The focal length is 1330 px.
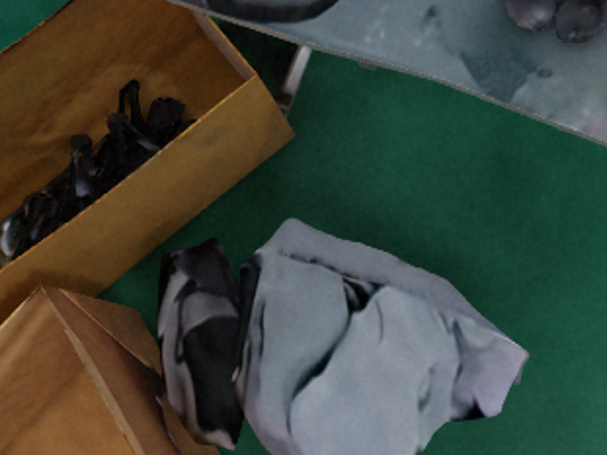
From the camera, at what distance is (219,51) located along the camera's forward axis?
9.392 feet

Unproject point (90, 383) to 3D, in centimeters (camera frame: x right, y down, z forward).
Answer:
(-45.5, 33.3, 284.1)

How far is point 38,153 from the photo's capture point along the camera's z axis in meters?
2.841

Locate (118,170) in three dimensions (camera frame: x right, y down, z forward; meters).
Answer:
(-0.392, -0.120, 2.791)

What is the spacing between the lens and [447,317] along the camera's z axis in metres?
2.275

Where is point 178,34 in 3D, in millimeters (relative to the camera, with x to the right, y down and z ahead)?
(-267, -413, 2814)

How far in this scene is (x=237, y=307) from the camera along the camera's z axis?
96.16 inches

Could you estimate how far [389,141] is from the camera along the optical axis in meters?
2.784

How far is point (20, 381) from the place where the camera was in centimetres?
261.9

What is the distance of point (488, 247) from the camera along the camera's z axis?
272.7cm

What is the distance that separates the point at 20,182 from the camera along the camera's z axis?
9.544 ft

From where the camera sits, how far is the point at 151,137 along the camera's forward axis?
2.807m
